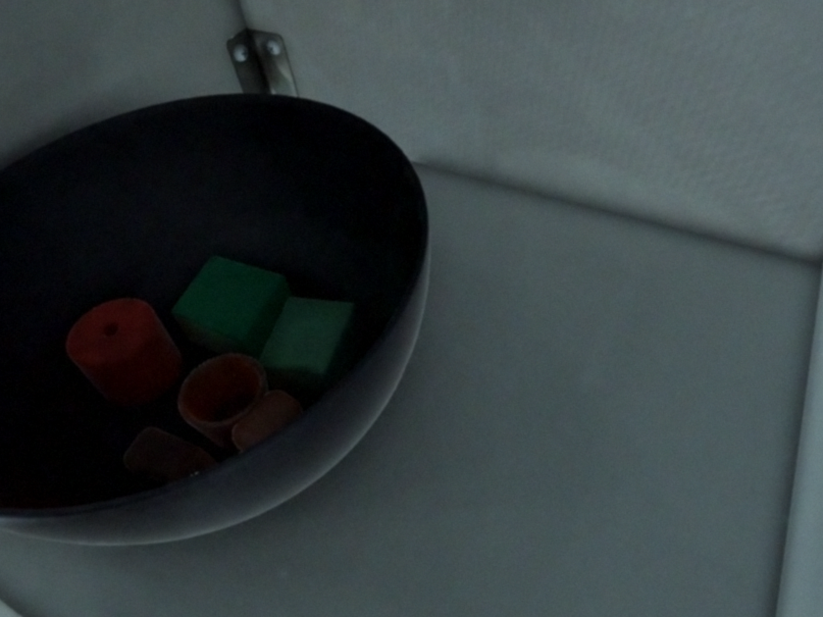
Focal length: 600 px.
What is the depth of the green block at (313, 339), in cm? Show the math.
Physical span ≈ 3.5 cm
Opposite edges: (292, 392), (330, 301)
Span in pixels = √((330 − 292)² + (392 − 301)²) = 99 px
Depth = focal length × physical span / span in pixels = 600 × 3.5 / 99 = 21.2 cm
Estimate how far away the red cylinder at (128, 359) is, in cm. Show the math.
Physical span ≈ 3.9 cm
Opposite edges: (94, 308), (155, 399)
Span in pixels = √((155 − 94)² + (399 − 308)²) = 110 px
Depth = focal length × physical span / span in pixels = 600 × 3.9 / 110 = 21.3 cm
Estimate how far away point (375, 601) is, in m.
0.175
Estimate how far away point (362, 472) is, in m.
0.201
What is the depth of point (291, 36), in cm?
29.1
